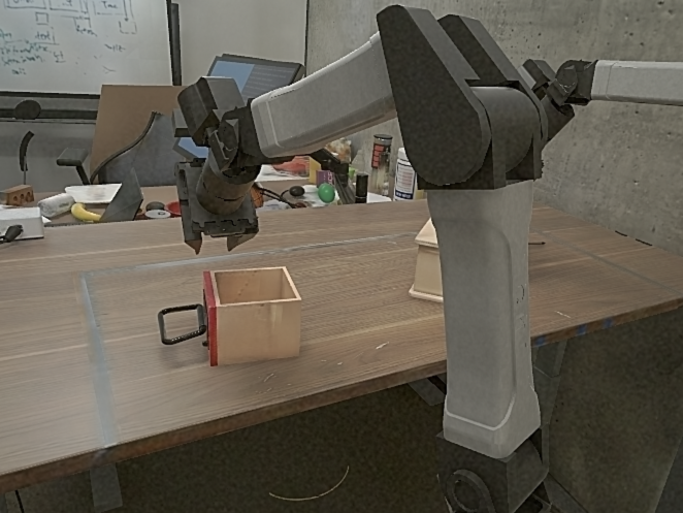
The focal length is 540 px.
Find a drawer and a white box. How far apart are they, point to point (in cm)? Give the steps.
Drawer: pixel (246, 324), depth ≈ 70.6 cm
White box: pixel (0, 221), depth ≈ 101.7 cm
Gap in the image plane ≈ 56.1 cm
Depth gap = 101.7 - 70.6 = 31.1 cm
Straight-line distance = √(gap in the image plane² + depth gap²) = √(56.1² + 31.1²) = 64.1 cm
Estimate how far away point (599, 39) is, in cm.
143.8
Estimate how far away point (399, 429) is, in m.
1.935
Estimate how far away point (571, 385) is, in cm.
164.8
